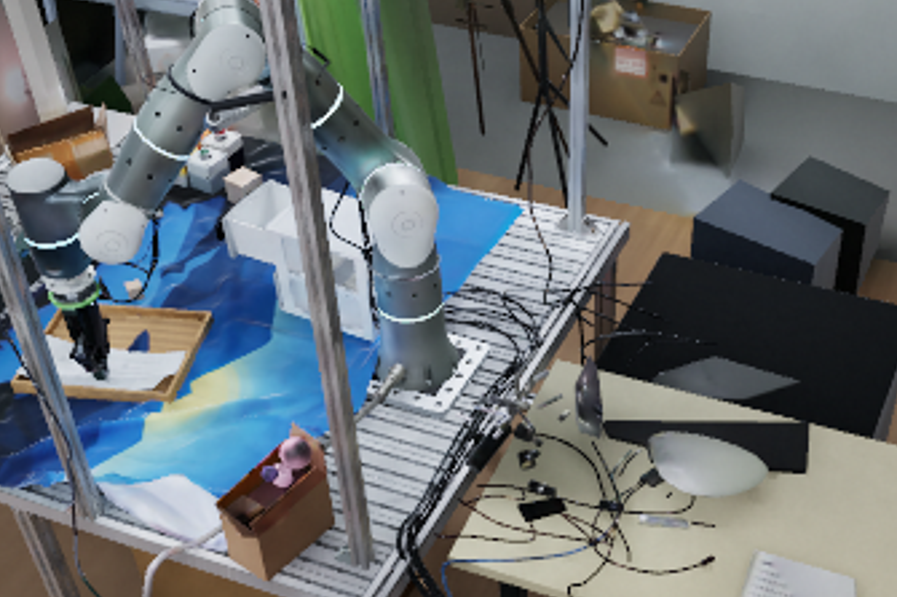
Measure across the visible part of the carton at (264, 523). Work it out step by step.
Physical span ≈ 23.4 cm
Opposite edges: (230, 559), (326, 460)
Span in the image = √((326 - 230)² + (559 - 460)²) = 138 px
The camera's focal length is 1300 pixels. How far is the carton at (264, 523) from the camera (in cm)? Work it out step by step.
Depth = focal length × physical span / span in the image = 1300 × 23.4 / 138 = 220.4 cm
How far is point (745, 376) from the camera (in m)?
2.69
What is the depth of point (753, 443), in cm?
241.0
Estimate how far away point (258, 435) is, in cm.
242.6
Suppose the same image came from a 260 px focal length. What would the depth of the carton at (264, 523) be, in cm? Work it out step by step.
Depth = focal length × physical span / span in the image = 260 × 23.4 / 138 = 44.1 cm
